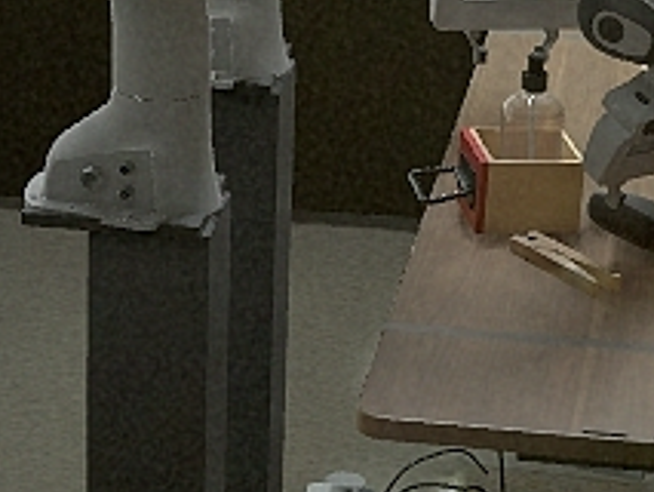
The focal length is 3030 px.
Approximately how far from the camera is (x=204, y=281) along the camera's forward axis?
3.437 meters

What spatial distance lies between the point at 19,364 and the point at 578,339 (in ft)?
7.102

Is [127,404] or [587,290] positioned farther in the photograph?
[127,404]

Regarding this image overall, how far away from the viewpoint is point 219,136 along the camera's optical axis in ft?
12.824

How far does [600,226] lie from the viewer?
345.3cm

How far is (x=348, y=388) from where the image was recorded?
16.846ft

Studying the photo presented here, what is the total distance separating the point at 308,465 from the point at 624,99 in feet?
5.474

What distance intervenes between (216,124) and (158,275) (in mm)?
501

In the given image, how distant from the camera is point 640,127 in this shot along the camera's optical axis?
3.288m

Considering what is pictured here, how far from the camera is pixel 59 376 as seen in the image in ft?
16.880

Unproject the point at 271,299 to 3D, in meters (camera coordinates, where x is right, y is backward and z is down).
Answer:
(-0.072, -3.983, 0.071)

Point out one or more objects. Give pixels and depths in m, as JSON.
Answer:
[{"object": "dispenser bottle", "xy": [520, 112], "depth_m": 3.420}, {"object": "red fronted drawer", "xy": [495, 201], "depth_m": 3.428}]

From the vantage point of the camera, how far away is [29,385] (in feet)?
16.755

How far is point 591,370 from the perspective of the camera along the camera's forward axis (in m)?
3.101

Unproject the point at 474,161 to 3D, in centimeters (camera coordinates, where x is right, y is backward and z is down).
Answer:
(16.8, -344.2, -9.6)

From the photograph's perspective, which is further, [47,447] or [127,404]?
[47,447]

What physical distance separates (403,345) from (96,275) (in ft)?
1.528

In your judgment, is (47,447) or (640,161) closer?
(640,161)
